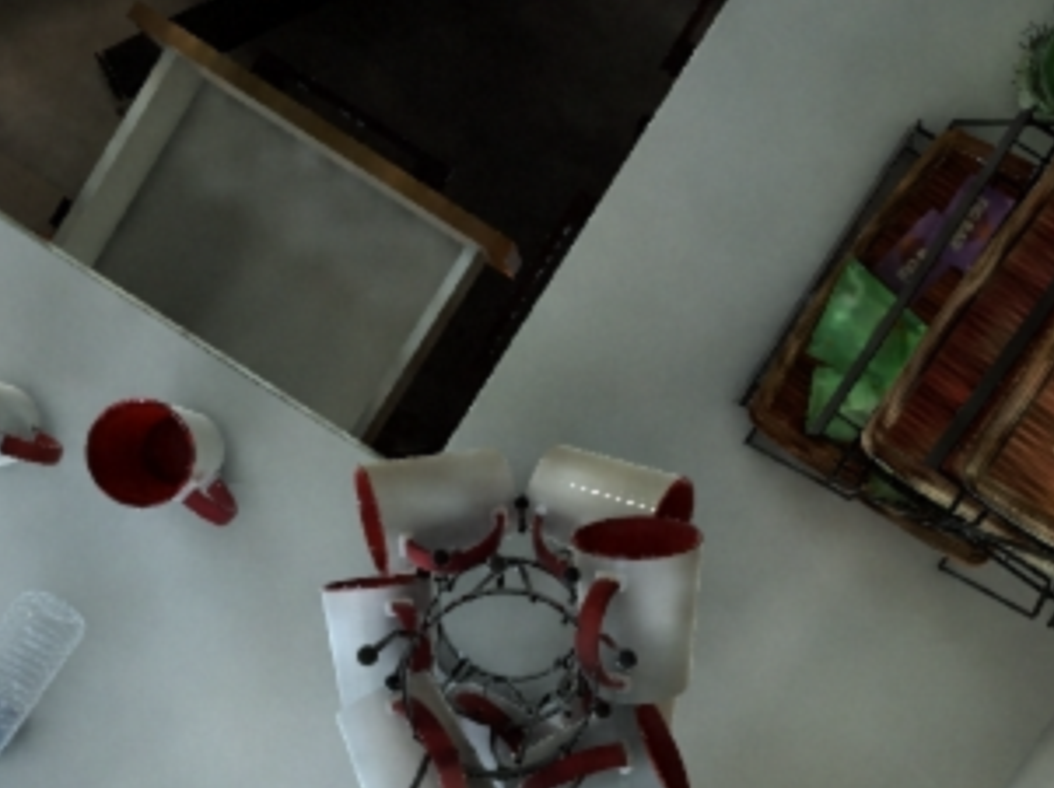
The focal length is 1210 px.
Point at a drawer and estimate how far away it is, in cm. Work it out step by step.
Location: (316, 306)
Edge pixels: (121, 122), (443, 329)
Apparent size = √((443 − 121)² + (329 − 122)²) = 383 px
True size ≈ 36.2 cm
Distance from the camera = focal length × true size ÷ apparent size = 1210 × 36.2 ÷ 383 = 114.4 cm
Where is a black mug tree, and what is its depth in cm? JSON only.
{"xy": [565, 747], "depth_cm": 79.0}
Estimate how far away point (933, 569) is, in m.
1.09
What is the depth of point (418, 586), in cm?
94.2
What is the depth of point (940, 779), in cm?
110.2
